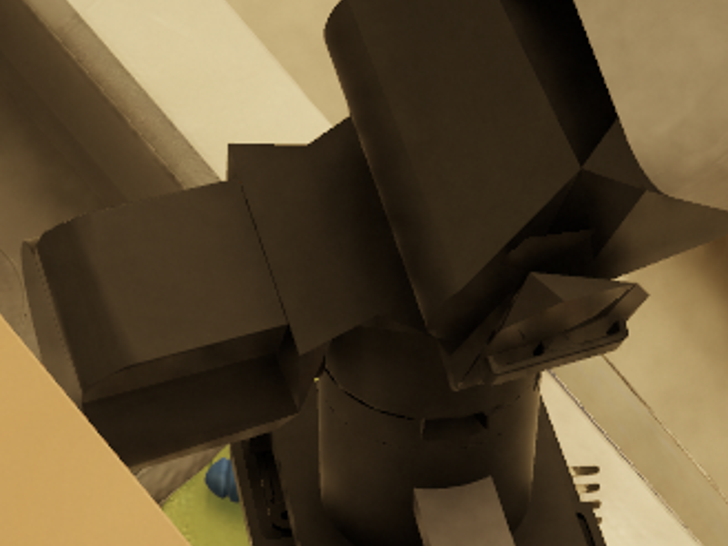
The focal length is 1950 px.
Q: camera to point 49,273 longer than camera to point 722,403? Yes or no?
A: no
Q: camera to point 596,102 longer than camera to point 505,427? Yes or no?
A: no
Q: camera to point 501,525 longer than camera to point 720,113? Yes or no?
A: yes
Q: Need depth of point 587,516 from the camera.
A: 0.54 m
